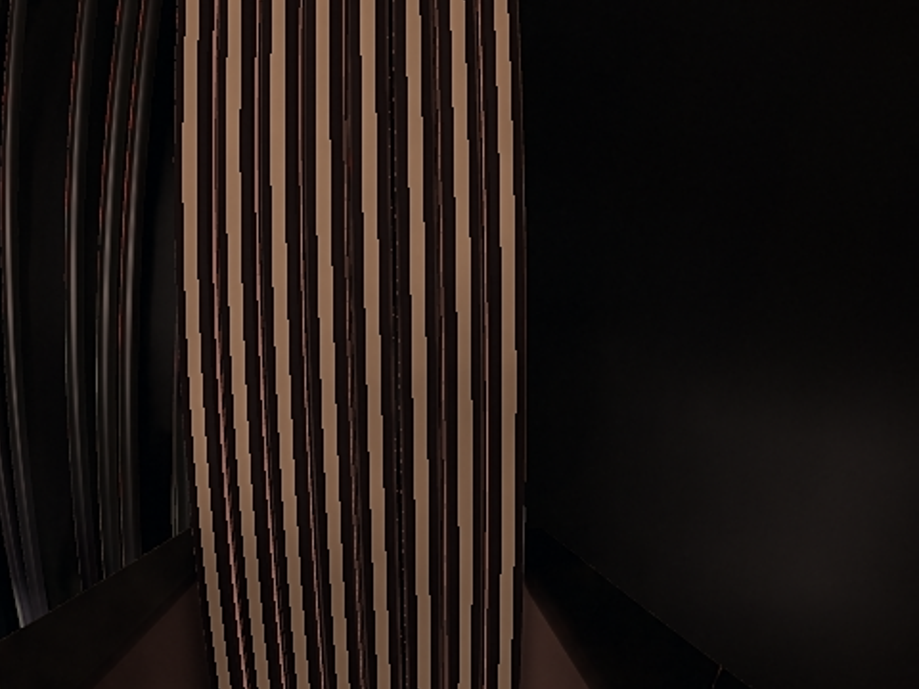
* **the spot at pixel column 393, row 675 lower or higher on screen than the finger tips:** lower
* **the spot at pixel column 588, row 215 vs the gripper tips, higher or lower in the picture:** higher
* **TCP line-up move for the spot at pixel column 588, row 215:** right 36mm and up 33mm
